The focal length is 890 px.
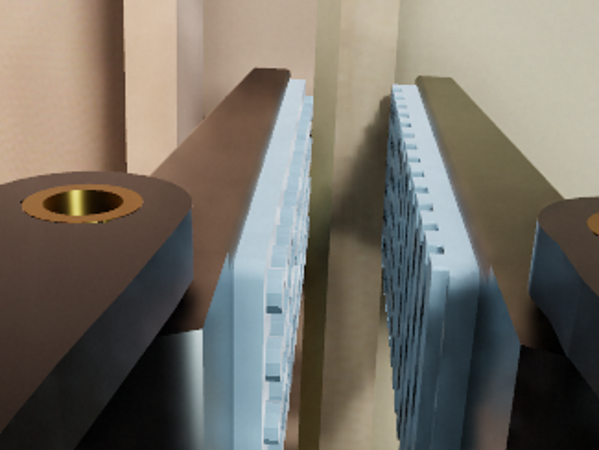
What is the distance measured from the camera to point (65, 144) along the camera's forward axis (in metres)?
0.223

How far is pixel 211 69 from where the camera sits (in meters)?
0.210

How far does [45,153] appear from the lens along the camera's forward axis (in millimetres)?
224

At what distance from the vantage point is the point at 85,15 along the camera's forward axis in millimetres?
216

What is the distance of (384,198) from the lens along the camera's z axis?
0.115 meters

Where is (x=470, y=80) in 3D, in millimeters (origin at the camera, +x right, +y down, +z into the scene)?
(23, -19, 119)

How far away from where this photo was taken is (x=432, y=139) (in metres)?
0.086

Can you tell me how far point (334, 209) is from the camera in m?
0.116

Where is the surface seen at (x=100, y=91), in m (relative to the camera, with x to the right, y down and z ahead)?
(-0.048, -0.032, 0.220)

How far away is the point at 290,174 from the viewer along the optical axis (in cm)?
8.2

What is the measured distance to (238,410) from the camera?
2.35 inches

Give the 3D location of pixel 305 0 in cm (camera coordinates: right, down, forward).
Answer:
(0.1, -5.1, 20.6)

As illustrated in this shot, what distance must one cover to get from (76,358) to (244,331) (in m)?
0.026
